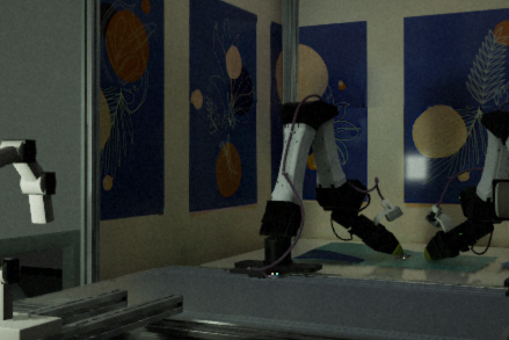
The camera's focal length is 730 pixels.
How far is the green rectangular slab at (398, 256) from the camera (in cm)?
201.3
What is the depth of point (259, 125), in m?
2.355
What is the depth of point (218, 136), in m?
2.112
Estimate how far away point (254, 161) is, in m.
2.323
